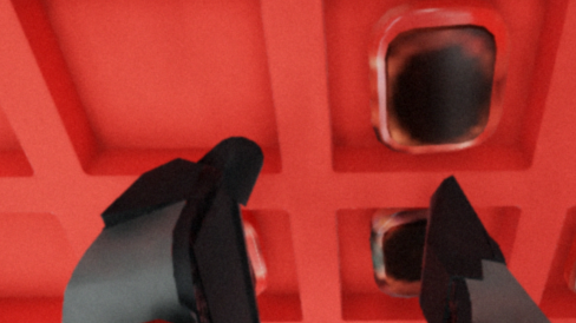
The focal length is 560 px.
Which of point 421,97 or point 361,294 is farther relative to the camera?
point 361,294

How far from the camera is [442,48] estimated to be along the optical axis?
12.3cm

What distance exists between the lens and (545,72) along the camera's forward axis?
12.6 centimetres

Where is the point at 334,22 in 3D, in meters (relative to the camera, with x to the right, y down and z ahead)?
(0.011, -0.033, 0.131)

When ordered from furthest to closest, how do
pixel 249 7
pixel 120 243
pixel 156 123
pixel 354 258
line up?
pixel 354 258 > pixel 156 123 > pixel 249 7 > pixel 120 243

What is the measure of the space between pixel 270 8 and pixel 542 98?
68mm

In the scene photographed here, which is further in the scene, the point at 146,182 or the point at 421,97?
the point at 421,97

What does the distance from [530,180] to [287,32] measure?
2.96 inches

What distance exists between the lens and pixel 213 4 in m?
0.130

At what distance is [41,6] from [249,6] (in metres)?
0.047

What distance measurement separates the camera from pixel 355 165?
146 mm

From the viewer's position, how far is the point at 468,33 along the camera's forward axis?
12.0 centimetres

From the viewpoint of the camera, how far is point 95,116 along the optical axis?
0.499ft

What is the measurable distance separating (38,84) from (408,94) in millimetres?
86

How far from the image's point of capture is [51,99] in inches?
5.33

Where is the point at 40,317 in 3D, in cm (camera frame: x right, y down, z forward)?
(-8.3, 5.3, 19.5)

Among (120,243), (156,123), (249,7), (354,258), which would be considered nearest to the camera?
(120,243)

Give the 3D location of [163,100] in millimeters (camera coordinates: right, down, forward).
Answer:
(-32, -16, 148)

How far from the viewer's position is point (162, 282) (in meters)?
0.086

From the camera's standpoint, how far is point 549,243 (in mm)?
156

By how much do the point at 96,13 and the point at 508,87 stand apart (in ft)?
0.335

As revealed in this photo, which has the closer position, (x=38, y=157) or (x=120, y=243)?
(x=120, y=243)

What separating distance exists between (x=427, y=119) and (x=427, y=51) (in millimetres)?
19
